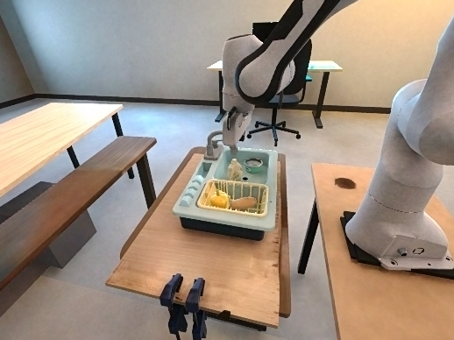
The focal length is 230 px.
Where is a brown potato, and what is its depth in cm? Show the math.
Position in the image: (243, 202)
Edges: (230, 204), (256, 201)
Size in the image = √((256 - 230)² + (204 - 201)²) = 26 px
Physical size ≈ 7.4 cm
Depth = focal length · physical size / size in the image = 230 · 7.4 / 26 = 65.5 cm
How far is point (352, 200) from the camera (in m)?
0.749
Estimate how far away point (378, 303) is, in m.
0.472
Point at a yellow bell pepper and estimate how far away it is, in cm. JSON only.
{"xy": [222, 196], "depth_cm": 59.6}
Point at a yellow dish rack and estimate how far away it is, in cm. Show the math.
Position in the image: (211, 187)
Edges: (200, 194), (267, 201)
Size in the image = √((267 - 200)² + (201 - 194)²) = 67 px
Physical size ≈ 18.2 cm
Depth = focal length · physical size / size in the image = 230 · 18.2 / 67 = 62.5 cm
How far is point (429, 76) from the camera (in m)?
0.372
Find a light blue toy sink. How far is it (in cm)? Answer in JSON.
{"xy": [206, 171], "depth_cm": 81.0}
